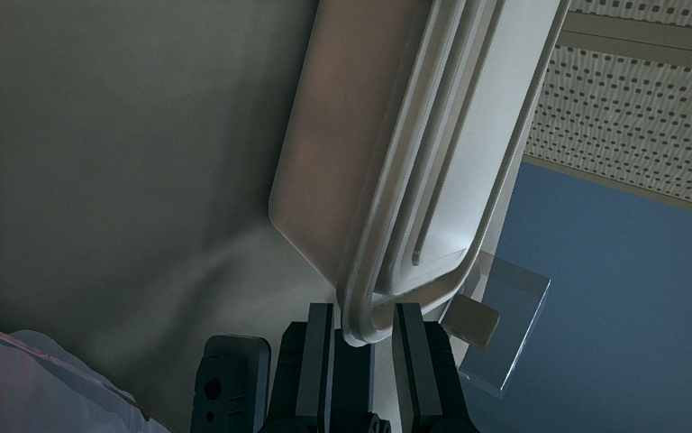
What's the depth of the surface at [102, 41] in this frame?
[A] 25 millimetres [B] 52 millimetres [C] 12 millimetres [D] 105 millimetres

D

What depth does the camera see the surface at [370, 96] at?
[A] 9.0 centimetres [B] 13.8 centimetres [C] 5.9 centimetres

B

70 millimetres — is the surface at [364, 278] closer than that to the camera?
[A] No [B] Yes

A

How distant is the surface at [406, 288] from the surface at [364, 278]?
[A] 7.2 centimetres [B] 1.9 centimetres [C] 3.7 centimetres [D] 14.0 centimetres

C

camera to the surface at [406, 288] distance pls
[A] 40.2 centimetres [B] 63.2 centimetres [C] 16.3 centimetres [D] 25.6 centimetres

C

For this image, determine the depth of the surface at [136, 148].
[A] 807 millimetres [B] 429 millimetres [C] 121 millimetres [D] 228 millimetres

C

